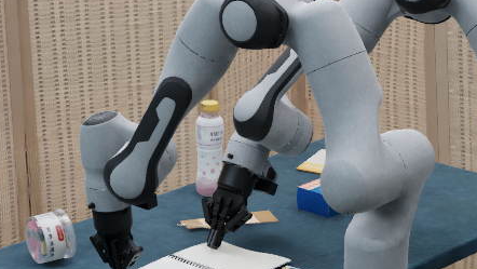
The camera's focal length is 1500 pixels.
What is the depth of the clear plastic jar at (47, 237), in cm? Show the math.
True size ≈ 9.5 cm
Endpoints: (41, 214), (53, 260)
Size in pixels = √((53 - 41)² + (260 - 214)²) = 48 px
Distance from the camera = focal length · true size / size in pixels = 1500 · 9.5 / 48 = 296.9 cm
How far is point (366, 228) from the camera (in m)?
2.566
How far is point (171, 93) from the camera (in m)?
2.615
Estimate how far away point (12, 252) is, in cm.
311.3
